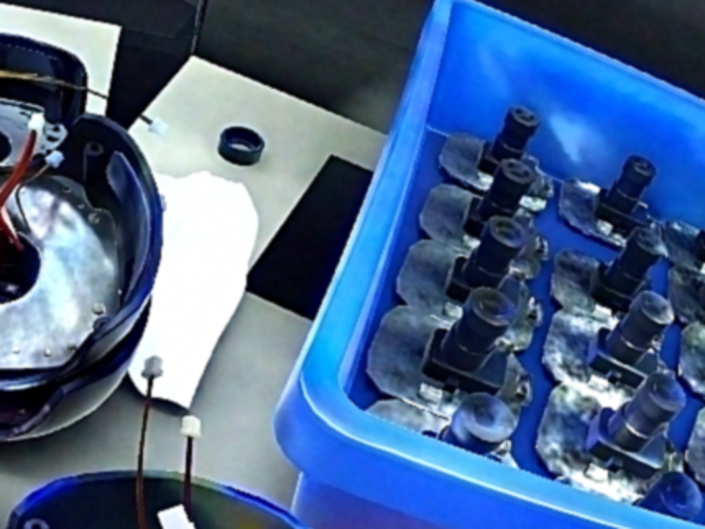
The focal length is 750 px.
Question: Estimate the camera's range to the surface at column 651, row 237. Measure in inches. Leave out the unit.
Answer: 11.5

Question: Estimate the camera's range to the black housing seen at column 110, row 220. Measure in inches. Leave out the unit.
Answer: 7.9

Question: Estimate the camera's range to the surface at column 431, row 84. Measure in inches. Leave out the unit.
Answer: 10.3

